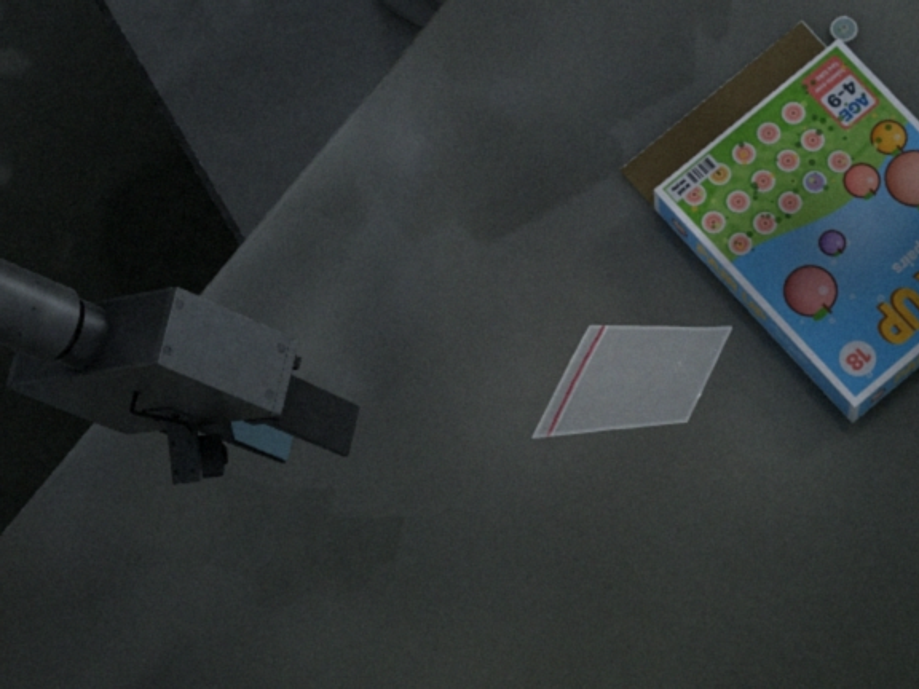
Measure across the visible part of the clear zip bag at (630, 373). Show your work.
Actual size ≈ 6.5 cm
Endpoints: (625, 325), (636, 427)
Apparent size = √((636 − 625)² + (427 − 325)²) = 103 px
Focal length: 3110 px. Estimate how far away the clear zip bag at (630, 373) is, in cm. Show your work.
Distance = focal length × actual size ÷ apparent size = 3110 × 6.5 ÷ 103 = 196.3 cm
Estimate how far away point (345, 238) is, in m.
1.930
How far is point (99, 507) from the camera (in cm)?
188.4
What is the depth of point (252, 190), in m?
2.269
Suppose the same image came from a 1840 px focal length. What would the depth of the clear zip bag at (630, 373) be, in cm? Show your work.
Distance = focal length × actual size ÷ apparent size = 1840 × 6.5 ÷ 103 = 116.1 cm
